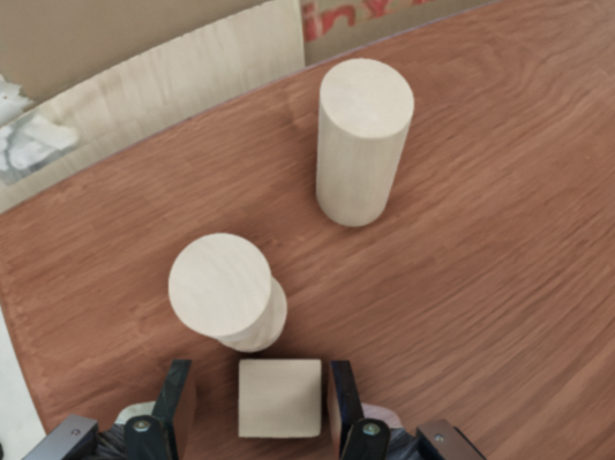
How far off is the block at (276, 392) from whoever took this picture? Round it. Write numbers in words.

Fifteen centimetres.

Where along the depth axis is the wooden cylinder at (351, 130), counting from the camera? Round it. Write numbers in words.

Thirteen centimetres.

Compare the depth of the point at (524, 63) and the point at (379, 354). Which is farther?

The point at (524, 63).

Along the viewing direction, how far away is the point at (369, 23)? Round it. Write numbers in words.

Twenty-three centimetres.

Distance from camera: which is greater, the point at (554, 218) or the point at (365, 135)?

The point at (554, 218).

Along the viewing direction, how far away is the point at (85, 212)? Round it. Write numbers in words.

Eighteen centimetres.

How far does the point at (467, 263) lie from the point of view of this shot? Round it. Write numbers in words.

Nineteen centimetres.

